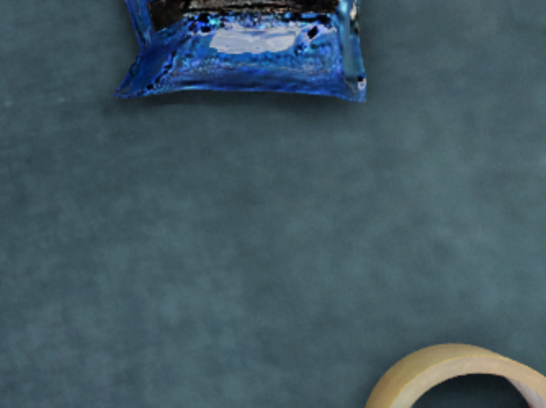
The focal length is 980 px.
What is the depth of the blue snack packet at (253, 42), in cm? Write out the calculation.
Physical size ~ 10.8 cm
Opposite edges: (138, 42), (359, 42)
Size in pixels = 359 - 138 = 221 px
Distance from the camera = focal length * physical size / size in pixels = 980 * 10.8 / 221 = 47.9 cm
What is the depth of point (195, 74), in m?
0.46
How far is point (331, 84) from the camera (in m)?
0.46
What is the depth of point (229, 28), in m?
0.45
